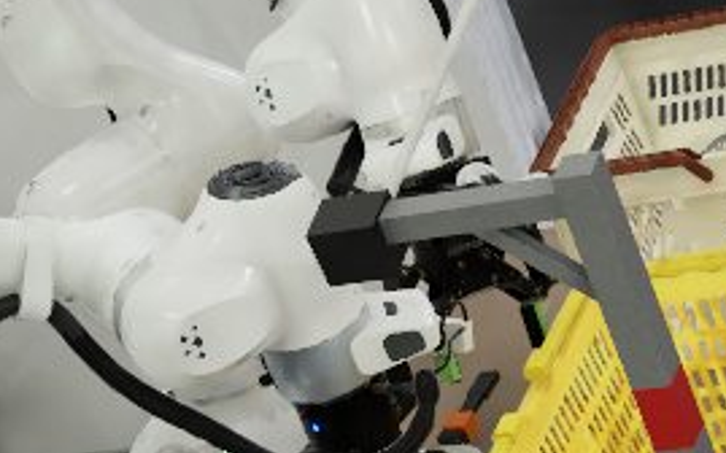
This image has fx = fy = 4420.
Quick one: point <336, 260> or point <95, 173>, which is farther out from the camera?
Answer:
point <95, 173>
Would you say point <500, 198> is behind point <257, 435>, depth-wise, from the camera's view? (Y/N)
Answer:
N
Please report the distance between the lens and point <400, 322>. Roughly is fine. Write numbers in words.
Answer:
three hundred twenty-nine centimetres
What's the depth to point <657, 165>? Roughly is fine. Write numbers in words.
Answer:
three hundred sixty-five centimetres
